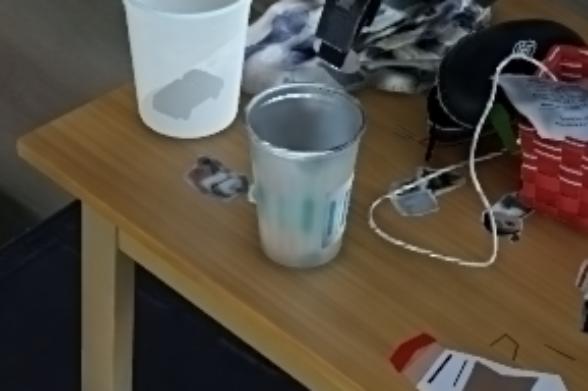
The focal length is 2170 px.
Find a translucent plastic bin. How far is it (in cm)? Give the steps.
Pixel: (194, 43)
Edges: (130, 39), (246, 39)
Size in pixels = 246 - 130 = 116 px
Real size ≈ 9.6 cm
Distance = focal length * real size / size in pixels = 2170 * 9.6 / 116 = 179.6 cm
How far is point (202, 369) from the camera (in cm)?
238.5
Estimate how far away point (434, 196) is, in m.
1.772
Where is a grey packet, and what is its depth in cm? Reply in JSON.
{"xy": [558, 115], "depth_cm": 170.5}
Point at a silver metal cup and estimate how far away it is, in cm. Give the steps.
Pixel: (296, 174)
Edges: (274, 262), (312, 81)
Size in pixels = sqrt((312 - 274)^2 + (262 - 81)^2) = 185 px
Real size ≈ 14.5 cm
Distance = focal length * real size / size in pixels = 2170 * 14.5 / 185 = 170.1 cm
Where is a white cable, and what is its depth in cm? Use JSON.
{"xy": [501, 127], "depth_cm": 169.0}
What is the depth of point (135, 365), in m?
2.391
